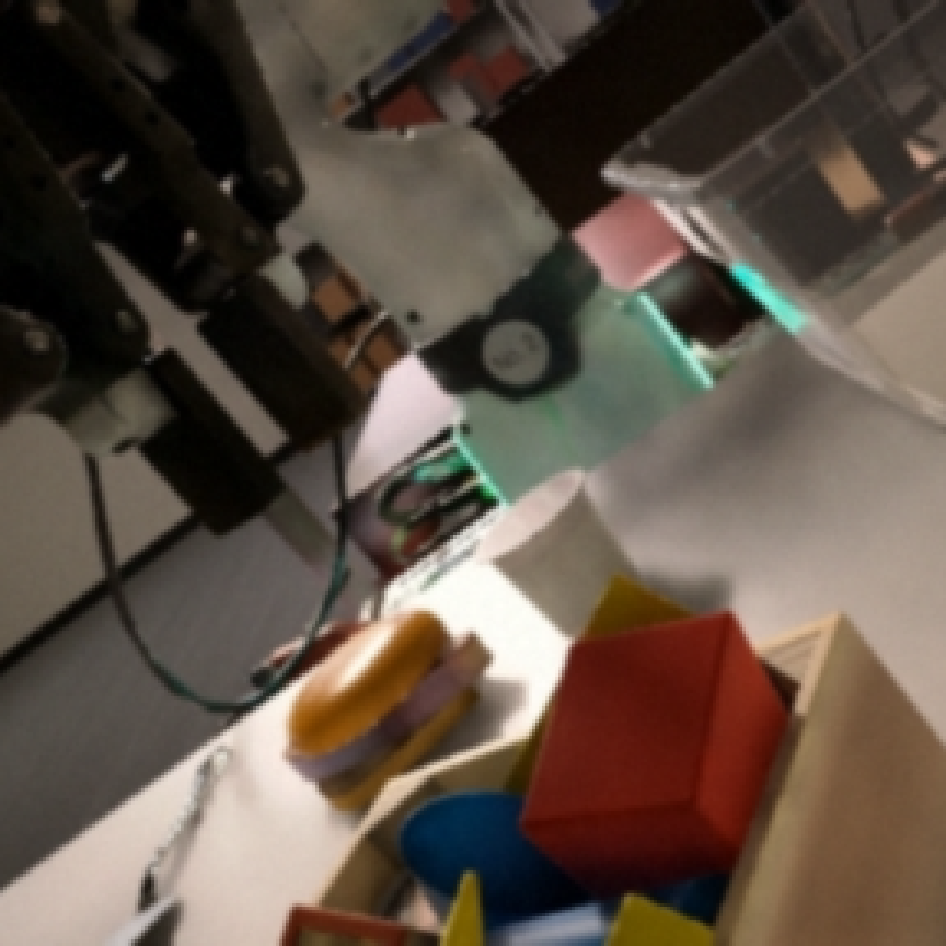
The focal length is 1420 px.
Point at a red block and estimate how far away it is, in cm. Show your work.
Location: (645, 760)
Edges: (548, 724), (764, 785)
Apparent span = sqrt((764 - 548)**2 + (785 - 724)**2) = 224 px
Actual span ~ 3.8 cm
Distance = focal length * actual span / apparent span = 1420 * 3.8 / 224 = 24.1 cm
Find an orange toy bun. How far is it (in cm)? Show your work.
Location: (366, 665)
Edges: (295, 748), (433, 611)
Apparent span = sqrt((433 - 295)**2 + (748 - 611)**2) = 194 px
Actual span ~ 7.0 cm
Distance = focal length * actual span / apparent span = 1420 * 7.0 / 194 = 51.2 cm
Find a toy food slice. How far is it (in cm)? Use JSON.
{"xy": [359, 789], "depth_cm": 50.7}
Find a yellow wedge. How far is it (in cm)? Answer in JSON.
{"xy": [468, 934], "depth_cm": 21.9}
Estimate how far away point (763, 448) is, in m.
0.548
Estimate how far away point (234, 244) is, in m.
0.297
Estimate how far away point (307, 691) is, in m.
0.529
